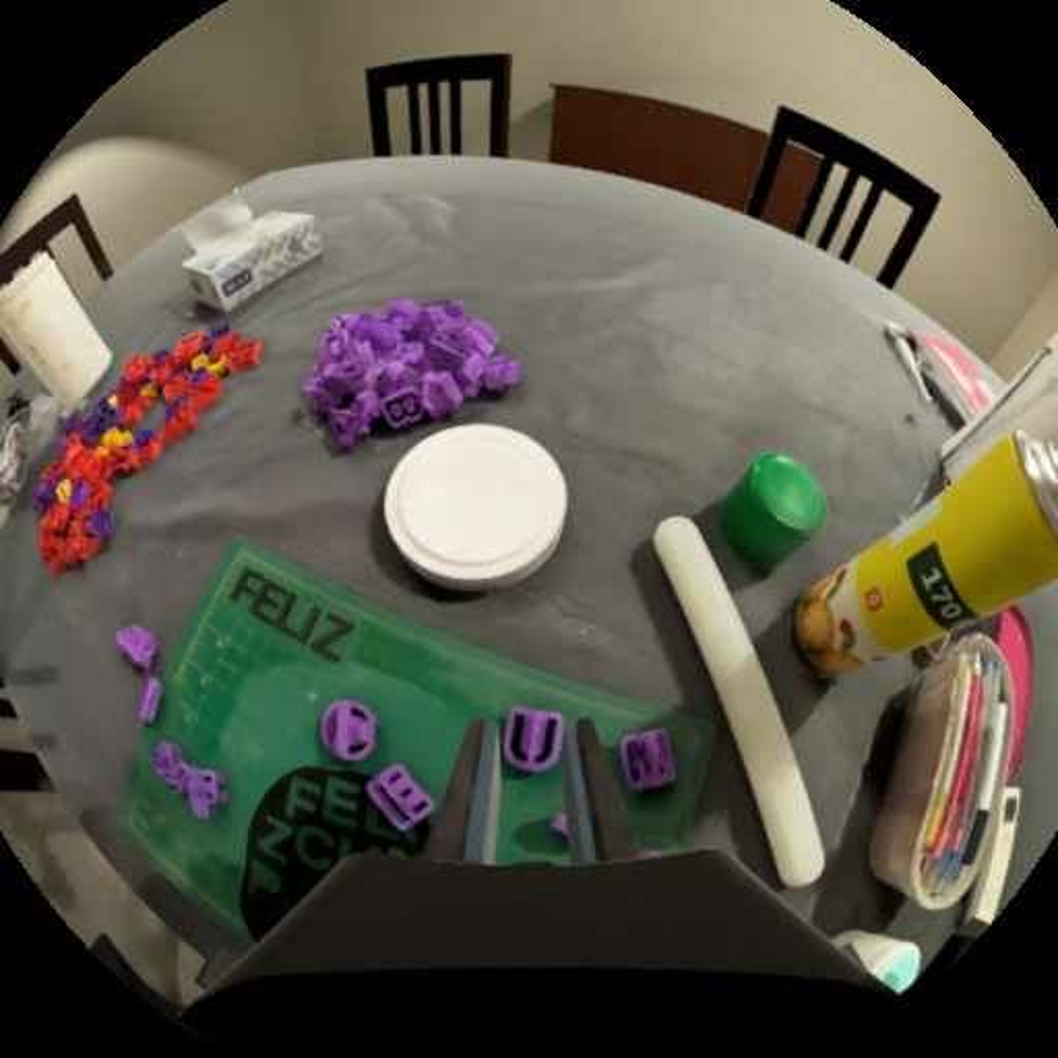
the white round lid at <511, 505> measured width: 98 mm.
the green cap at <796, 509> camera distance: 200 mm.
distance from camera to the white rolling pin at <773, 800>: 148 mm.
